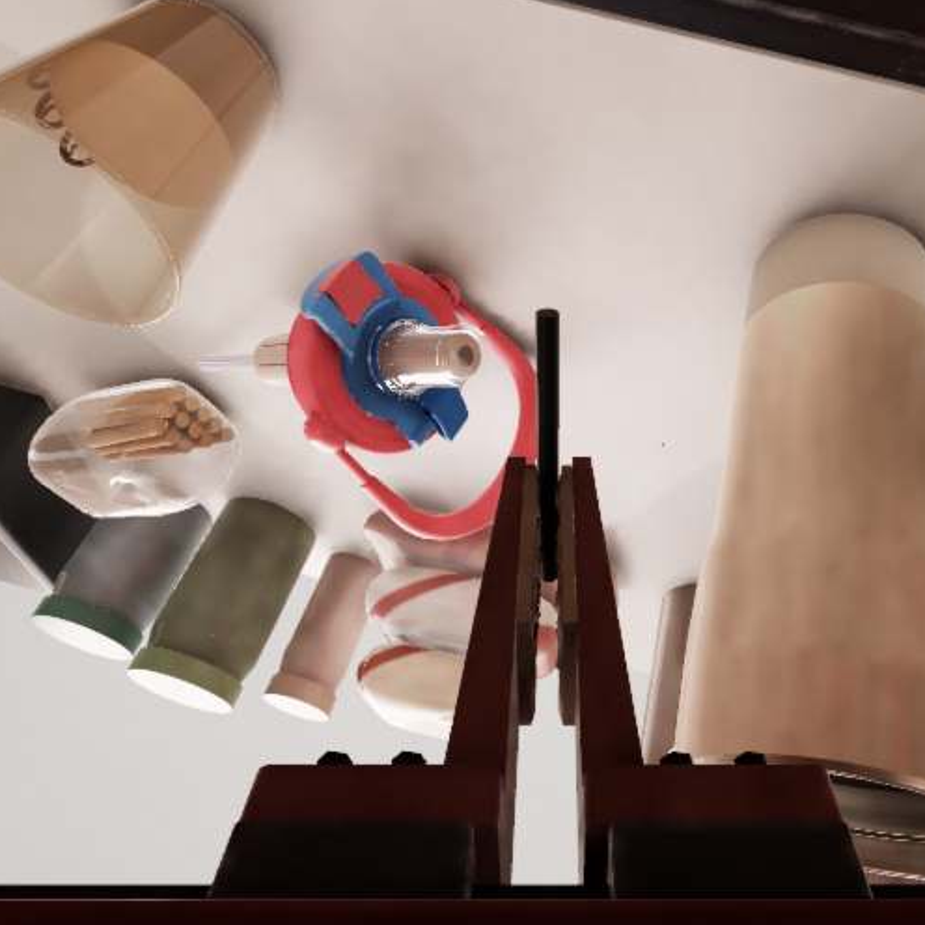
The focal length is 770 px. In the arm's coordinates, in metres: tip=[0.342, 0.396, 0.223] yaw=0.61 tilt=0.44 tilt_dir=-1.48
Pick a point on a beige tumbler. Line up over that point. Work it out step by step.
Beige tumbler: at (873, 653)
Going straight down, the gripper lands at: (673, 56)
Error right in the picture ≈ 0.073 m
Error up in the picture ≈ -0.045 m
Picture right, in the arm's axes = (cos(yaw), sin(yaw)) = (cos(0.61), sin(0.61)) = (0.820, 0.573)
Picture up, in the arm's axes = (-sin(yaw), cos(yaw)) = (-0.573, 0.820)
Move = error right * picture right + error up * picture up = 0.073 * (0.820, 0.573) + (-0.045) * (-0.573, 0.820) = (0.086, 0.005) m
Target = tip + move = (0.342, 0.396) + (0.086, 0.005) = (0.428, 0.401) m
Distance to move = sqrt(0.086^2 + 0.005^2) = 0.086 m
Lined up already (within 0.02 m)? 0.086 >= 0.02, so no
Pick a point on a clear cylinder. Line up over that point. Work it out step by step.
Clear cylinder: at (396, 364)
Going straight down, the gripper lands at: (673, 56)
Error right in the picture ≈ -0.096 m
Error up in the picture ≈ -0.117 m
Picture right, in the arm's axes = (cos(yaw), sin(yaw)) = (cos(0.61), sin(0.61)) = (0.820, 0.573)
Picture up, in the arm's axes = (-sin(yaw), cos(yaw)) = (-0.573, 0.820)
Move = error right * picture right + error up * picture up = -0.096 * (0.820, 0.573) + (-0.117) * (-0.573, 0.820) = (-0.012, -0.151) m
Target = tip + move = (0.342, 0.396) + (-0.012, -0.151) = (0.330, 0.245) m
Distance to move = sqrt((-0.012)^2 + (-0.151)^2) = 0.151 m
Lined up already (within 0.02 m)? 0.151 >= 0.02, so no
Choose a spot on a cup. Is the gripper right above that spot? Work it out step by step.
Cup: at (151, 99)
Going straight down, the gripper lands at: (673, 56)
Error right in the picture ≈ -0.161 m
Error up in the picture ≈ -0.001 m
Picture right, in the arm's axes = (cos(yaw), sin(yaw)) = (cos(0.61), sin(0.61)) = (0.820, 0.573)
Picture up, in the arm's axes = (-sin(yaw), cos(yaw)) = (-0.573, 0.820)
Move = error right * picture right + error up * picture up = -0.161 * (0.820, 0.573) + (-0.001) * (-0.573, 0.820) = (-0.131, -0.093) m
Target = tip + move = (0.342, 0.396) + (-0.131, -0.093) = (0.211, 0.303) m
Distance to move = sqrt((-0.131)^2 + (-0.093)^2) = 0.161 m
Lined up (within 0.02 m)? 0.161 >= 0.02, so no
